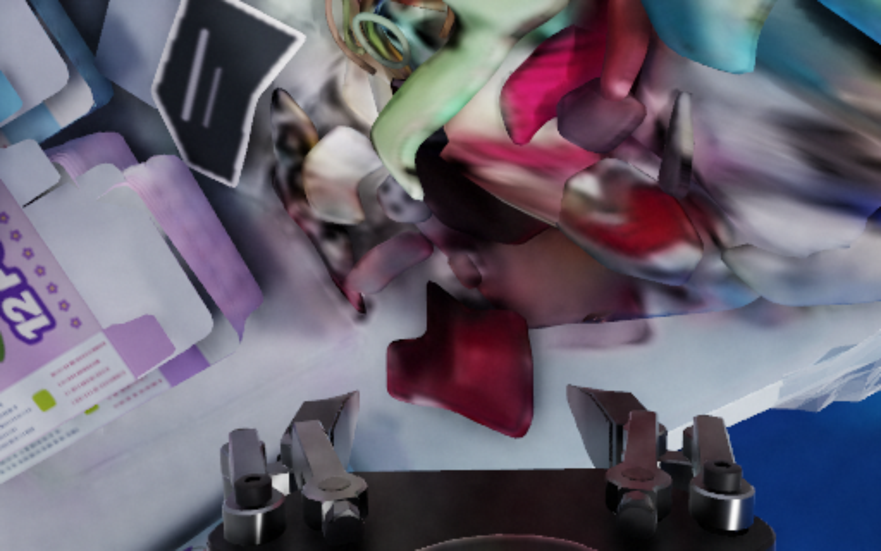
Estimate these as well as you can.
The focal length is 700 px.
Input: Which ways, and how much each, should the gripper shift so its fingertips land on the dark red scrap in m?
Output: Right: 0.002 m, then up: 0.002 m, then forward: 0.042 m.
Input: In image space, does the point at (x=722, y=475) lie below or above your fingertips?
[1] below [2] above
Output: 1
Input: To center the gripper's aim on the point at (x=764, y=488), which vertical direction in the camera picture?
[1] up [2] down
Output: 2
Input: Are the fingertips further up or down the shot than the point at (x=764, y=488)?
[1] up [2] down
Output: 1
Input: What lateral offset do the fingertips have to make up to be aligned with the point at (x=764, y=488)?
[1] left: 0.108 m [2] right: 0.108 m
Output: 2
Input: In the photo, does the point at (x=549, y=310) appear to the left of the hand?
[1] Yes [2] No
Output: 2
